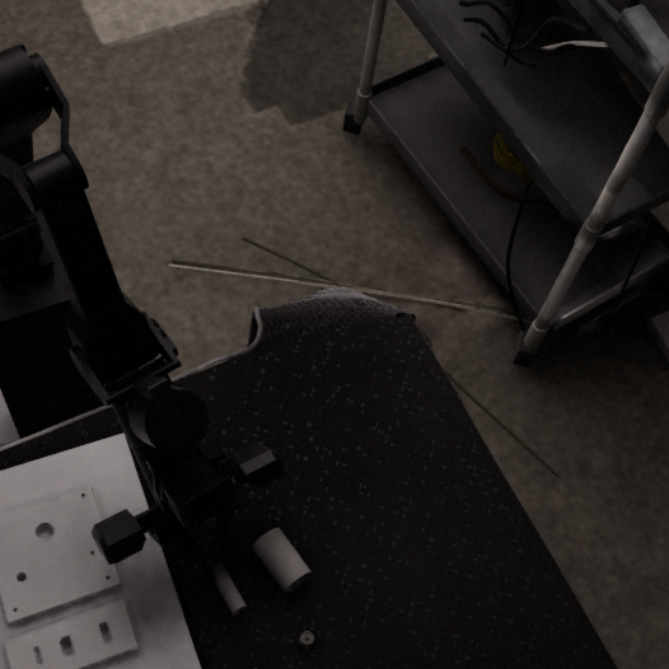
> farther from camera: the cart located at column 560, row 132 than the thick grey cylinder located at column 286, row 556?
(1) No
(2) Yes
(2) Yes
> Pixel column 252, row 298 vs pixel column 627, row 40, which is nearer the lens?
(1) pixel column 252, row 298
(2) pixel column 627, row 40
(2) pixel column 627, row 40
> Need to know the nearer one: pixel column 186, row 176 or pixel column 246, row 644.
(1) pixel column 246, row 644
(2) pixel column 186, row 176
(1) pixel column 246, row 644
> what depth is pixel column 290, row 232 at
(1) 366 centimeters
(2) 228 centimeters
(2) 228 centimeters
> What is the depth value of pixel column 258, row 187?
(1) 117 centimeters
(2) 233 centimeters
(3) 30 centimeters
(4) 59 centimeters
(2) 233 centimeters
